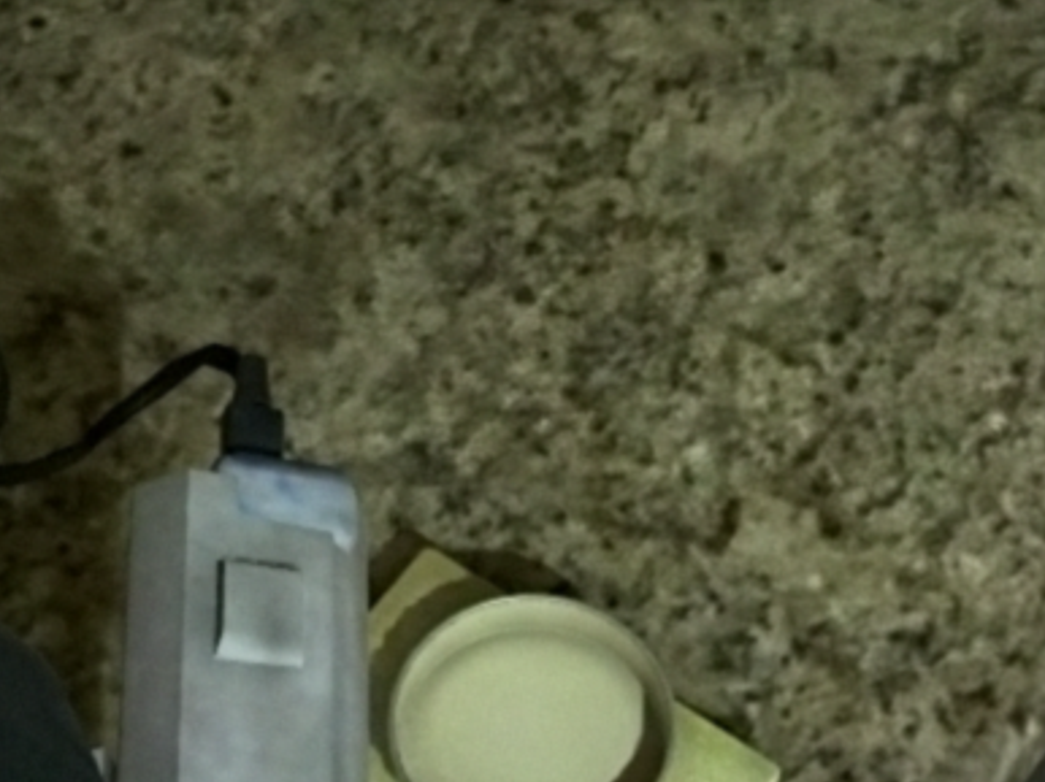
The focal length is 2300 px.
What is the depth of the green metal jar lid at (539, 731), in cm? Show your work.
True span ≈ 7.4 cm
Edges: (387, 731), (676, 731)
Span in pixels = 676 - 387 = 289 px
Depth = focal length · true span / span in pixels = 2300 · 7.4 / 289 = 58.9 cm
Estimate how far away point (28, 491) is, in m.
0.651
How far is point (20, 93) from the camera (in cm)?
72.4
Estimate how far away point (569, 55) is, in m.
0.747
